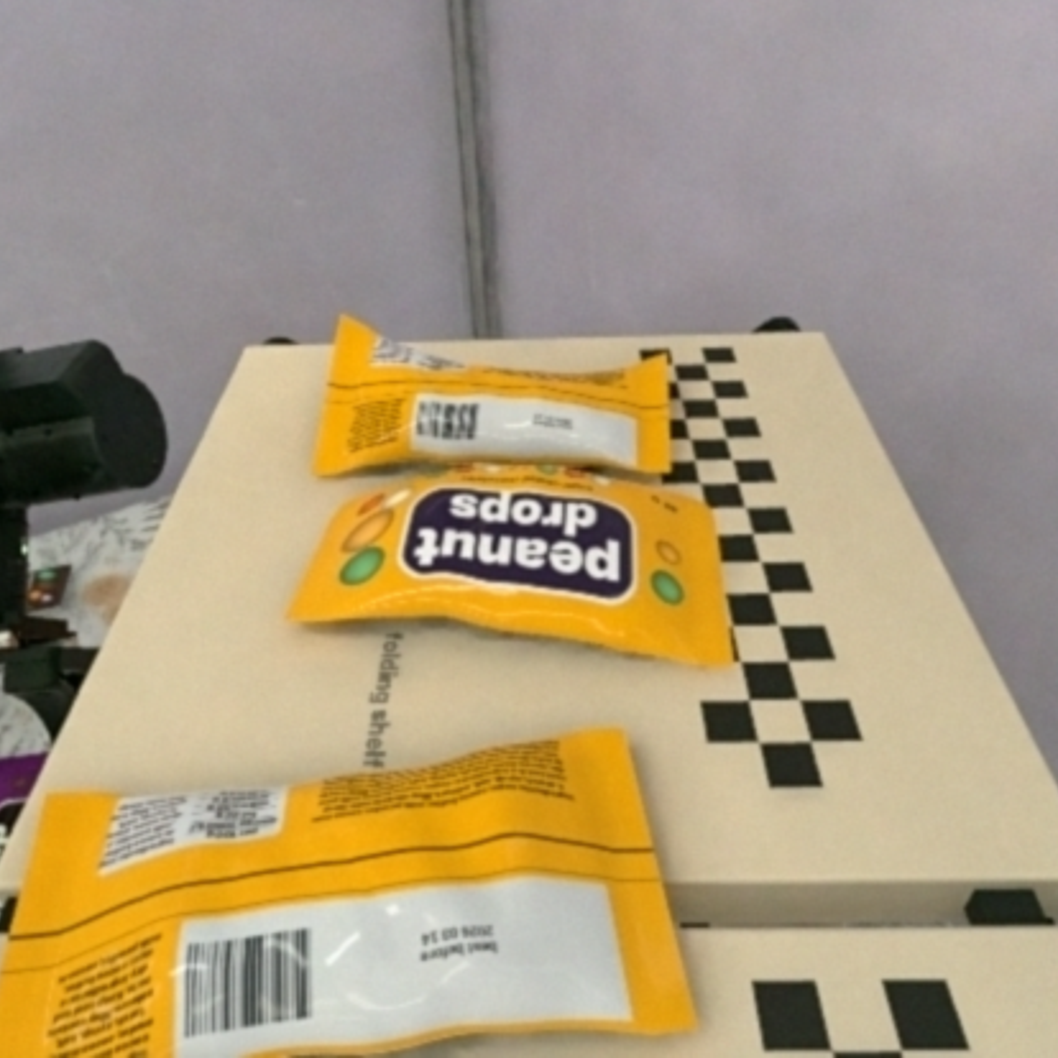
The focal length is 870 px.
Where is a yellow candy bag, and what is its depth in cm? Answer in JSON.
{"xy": [655, 604], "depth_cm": 24.1}
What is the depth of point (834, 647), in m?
0.238
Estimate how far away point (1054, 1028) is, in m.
0.166
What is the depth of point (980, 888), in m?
0.191
